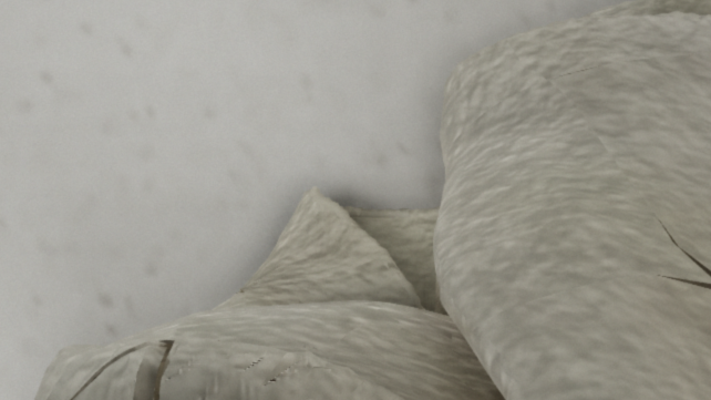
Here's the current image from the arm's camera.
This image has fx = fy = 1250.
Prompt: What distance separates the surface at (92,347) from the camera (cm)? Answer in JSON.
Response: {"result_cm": 11.0}

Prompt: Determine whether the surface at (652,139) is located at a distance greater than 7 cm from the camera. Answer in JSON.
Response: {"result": true}

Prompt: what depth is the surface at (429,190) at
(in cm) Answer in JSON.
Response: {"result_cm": 20.1}

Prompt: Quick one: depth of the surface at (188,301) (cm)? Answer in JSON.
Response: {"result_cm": 19.7}

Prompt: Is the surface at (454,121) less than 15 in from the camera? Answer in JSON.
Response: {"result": true}

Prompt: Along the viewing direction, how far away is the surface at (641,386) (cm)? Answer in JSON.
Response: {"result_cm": 10.5}

